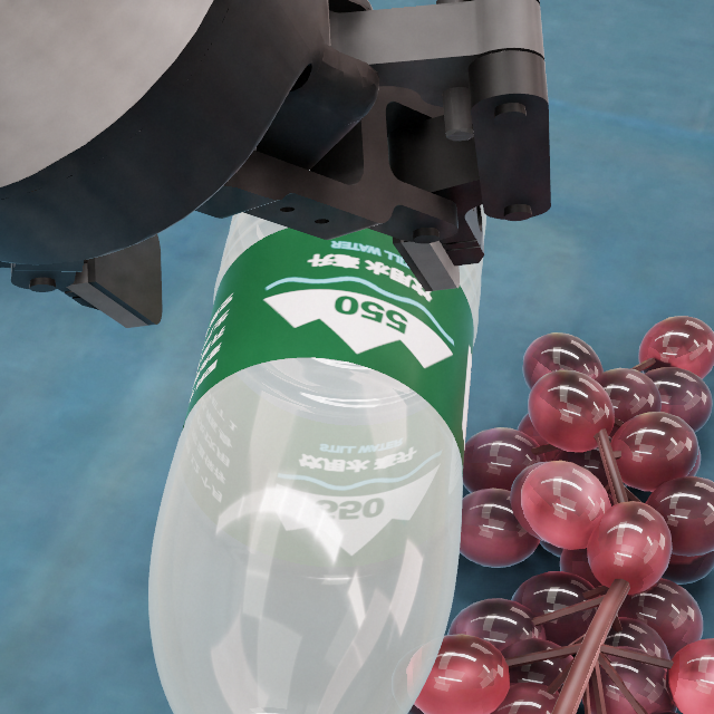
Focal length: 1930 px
(1) Taking depth into account, what's the distance between the surface at (52, 68) and the surface at (277, 333)? Measure in cm.
Solution: Around 20.6 centimetres.
(2) Estimate how far from the lens the surface at (277, 333) is. Measure in cm.
Solution: Around 41.8 centimetres.
(3) How far does the camera sit from the surface at (152, 109)? Measure in cm.
Solution: Around 24.8 centimetres.
(4) Which has the larger distance to the camera, the surface at (666, 299) or the surface at (247, 40)?
Solution: The surface at (666, 299).
(5) Please give distance of the surface at (247, 40) from the surface at (665, 644). Measure in cm.
Solution: Around 22.8 centimetres.
(6) How far off is the surface at (665, 644) from whoever took this picture? Measure in cm.
Solution: Around 44.1 centimetres.
(7) Of the surface at (52, 68) and the surface at (450, 222), which has the smaller depth?
Solution: The surface at (52, 68).
(8) Estimate the true distance between the surface at (450, 222) and the surface at (666, 299). Measure in cm.
Solution: Around 21.8 centimetres.
